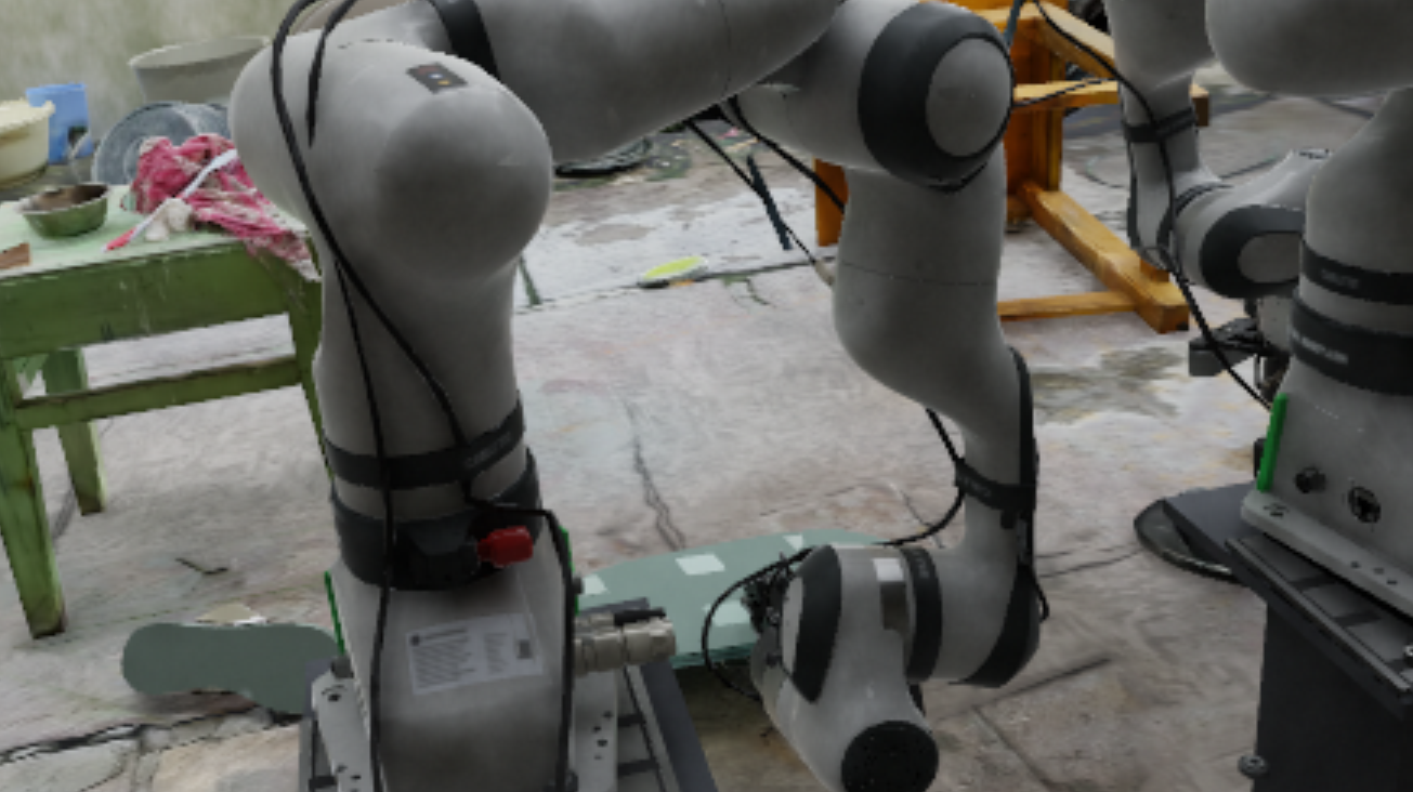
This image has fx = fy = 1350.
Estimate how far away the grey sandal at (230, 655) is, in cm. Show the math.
Actual size ≈ 9.7 cm
Endpoints: (225, 694), (238, 604)
Apparent size = √((238 − 225)² + (694 − 604)²) = 91 px
Depth = focal length × actual size ÷ apparent size = 1350 × 9.7 ÷ 91 = 143.9 cm
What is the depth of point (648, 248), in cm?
255.8
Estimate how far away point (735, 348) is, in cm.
207.7
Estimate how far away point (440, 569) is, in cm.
71.4
